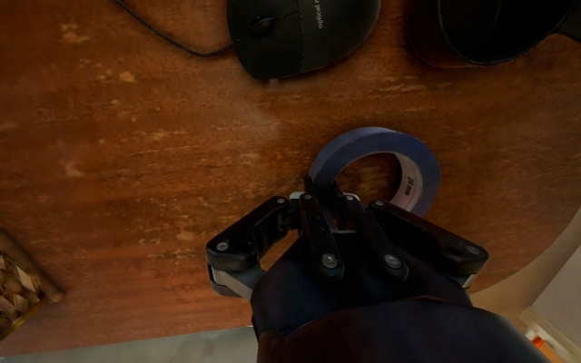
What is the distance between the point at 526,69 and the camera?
0.157 m

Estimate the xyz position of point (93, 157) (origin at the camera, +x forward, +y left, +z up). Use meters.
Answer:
(0.170, 0.182, 0.022)

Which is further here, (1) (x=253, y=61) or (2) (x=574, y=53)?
(2) (x=574, y=53)

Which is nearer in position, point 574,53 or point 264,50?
point 264,50

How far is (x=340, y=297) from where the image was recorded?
0.065 meters

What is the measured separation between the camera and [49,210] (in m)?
0.190

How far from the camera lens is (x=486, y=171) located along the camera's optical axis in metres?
0.194

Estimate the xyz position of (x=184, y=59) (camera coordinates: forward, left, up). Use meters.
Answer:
(0.144, 0.083, 0.095)

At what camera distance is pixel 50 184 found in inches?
7.04

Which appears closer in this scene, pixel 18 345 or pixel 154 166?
pixel 154 166

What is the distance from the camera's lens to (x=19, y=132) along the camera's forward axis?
0.159 m

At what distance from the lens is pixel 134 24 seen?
134mm

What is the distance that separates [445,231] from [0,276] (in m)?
0.399

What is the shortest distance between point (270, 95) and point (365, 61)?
0.082 meters

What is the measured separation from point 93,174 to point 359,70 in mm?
261

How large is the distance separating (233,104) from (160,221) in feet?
0.493

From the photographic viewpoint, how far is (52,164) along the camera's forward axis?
0.562ft
